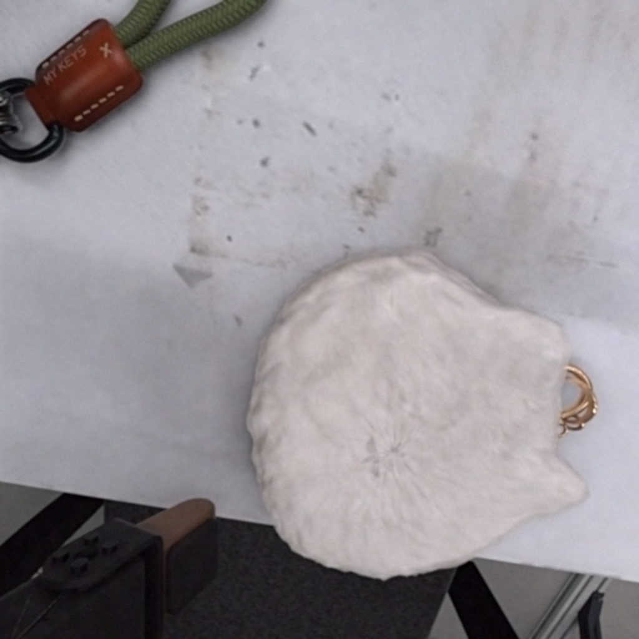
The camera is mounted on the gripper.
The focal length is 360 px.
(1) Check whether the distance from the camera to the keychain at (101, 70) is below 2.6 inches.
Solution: no
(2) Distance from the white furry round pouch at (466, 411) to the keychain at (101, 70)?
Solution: 7.0 inches
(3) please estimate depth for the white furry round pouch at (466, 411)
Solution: 5.3 inches
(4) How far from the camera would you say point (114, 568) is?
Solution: 3.8 inches
